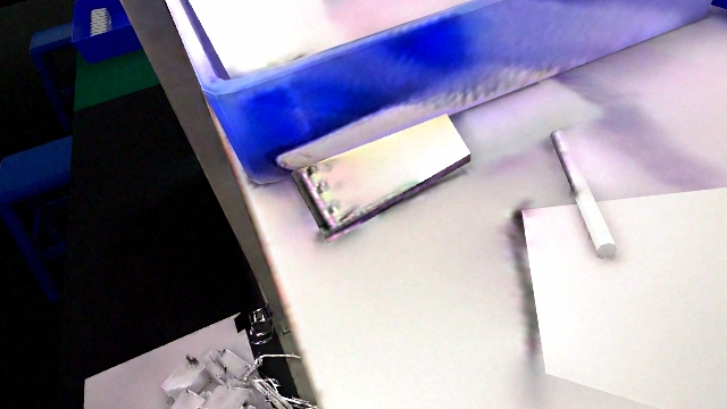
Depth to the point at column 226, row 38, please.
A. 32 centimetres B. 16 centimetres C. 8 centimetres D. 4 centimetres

A

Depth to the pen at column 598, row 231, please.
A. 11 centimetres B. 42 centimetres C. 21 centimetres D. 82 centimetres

C

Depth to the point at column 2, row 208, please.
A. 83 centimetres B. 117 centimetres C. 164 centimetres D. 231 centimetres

C

